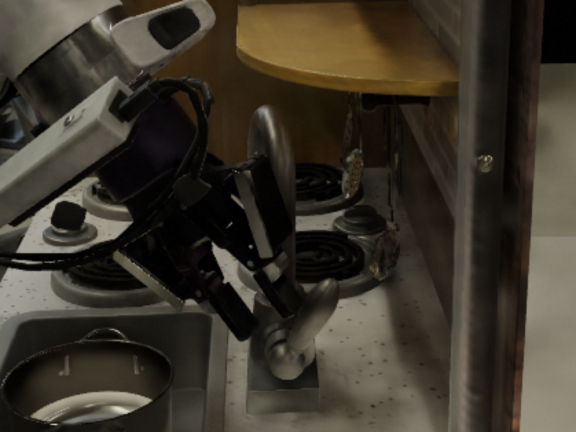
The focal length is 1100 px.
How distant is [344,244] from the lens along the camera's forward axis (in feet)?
3.293

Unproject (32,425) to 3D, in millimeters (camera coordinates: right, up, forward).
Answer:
(-181, -148, 772)

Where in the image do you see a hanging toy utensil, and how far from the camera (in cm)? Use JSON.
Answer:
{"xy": [386, 246], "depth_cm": 82.8}

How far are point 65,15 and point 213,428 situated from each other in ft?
0.944

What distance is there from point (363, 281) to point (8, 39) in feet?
1.277

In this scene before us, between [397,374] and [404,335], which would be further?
[404,335]

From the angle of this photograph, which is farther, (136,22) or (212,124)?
(212,124)

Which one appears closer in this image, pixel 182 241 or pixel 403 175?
pixel 182 241

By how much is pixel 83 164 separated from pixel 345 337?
0.317 meters

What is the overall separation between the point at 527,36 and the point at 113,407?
18.80 inches

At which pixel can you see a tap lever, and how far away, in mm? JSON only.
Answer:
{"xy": [316, 312], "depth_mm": 722}

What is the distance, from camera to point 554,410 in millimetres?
1823

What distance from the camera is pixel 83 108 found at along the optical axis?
2.056 feet

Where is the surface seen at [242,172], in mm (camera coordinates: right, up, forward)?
(-28, 27, 676)

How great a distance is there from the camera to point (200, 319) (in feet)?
2.974

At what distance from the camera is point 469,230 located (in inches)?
24.93

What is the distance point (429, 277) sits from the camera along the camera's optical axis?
0.965 metres

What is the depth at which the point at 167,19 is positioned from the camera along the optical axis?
68.9 centimetres

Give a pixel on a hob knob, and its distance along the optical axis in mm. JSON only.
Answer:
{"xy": [359, 211], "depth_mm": 1073}

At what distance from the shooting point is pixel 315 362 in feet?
2.587
